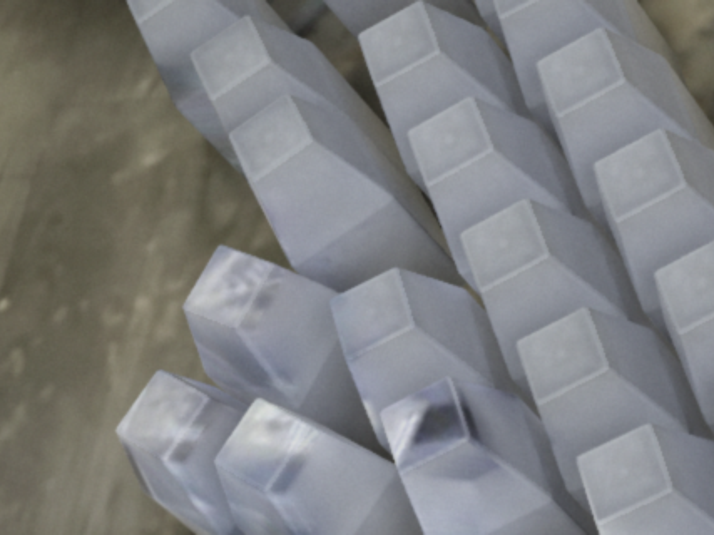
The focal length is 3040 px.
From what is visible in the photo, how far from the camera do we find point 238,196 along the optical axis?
138.6 cm

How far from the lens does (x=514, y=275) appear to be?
1.140 meters

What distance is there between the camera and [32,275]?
4.665ft

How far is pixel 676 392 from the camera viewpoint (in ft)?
3.734

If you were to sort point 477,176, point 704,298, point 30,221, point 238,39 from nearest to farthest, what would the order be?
point 704,298, point 477,176, point 238,39, point 30,221

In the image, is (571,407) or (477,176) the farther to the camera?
(477,176)

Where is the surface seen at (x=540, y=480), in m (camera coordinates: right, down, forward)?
(0.069, 0.080, 1.139)

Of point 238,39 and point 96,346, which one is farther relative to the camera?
point 96,346

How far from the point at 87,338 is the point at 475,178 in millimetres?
275

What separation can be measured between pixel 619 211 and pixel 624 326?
4.3 cm

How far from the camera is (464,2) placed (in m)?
1.349

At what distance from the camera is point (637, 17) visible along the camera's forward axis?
1.255 meters

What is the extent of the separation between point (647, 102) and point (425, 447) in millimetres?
163

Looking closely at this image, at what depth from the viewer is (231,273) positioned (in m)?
1.205

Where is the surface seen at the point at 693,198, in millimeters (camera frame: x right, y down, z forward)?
(125, -26, 1127)

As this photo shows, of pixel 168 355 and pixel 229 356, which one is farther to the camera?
pixel 168 355

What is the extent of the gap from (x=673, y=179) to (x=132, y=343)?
33.6cm

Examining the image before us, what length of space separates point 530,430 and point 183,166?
12.24 inches

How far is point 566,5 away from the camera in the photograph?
1203 millimetres

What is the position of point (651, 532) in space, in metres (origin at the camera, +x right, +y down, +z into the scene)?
(0.104, 0.094, 1.075)

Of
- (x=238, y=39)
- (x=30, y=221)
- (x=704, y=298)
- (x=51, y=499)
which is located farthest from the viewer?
(x=30, y=221)

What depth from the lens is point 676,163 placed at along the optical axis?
1.130 meters

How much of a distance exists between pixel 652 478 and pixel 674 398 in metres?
0.071
